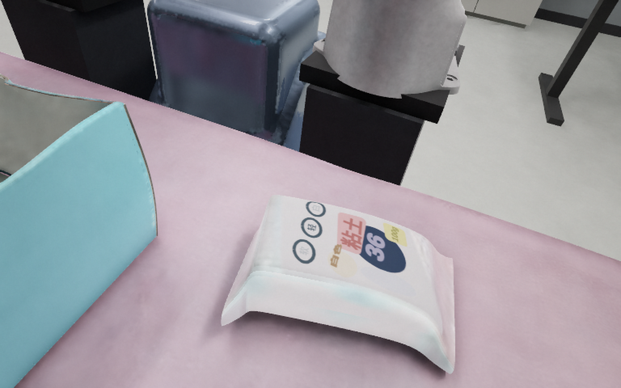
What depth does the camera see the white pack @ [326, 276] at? Somewhere near 8.0in.
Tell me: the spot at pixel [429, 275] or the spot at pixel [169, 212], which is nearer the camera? Looks like the spot at pixel [429, 275].
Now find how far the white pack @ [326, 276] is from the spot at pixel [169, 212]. Around 5.6in.
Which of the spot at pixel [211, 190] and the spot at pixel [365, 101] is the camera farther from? That's the spot at pixel [365, 101].
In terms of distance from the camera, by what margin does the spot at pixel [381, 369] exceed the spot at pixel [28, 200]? 2.2in.
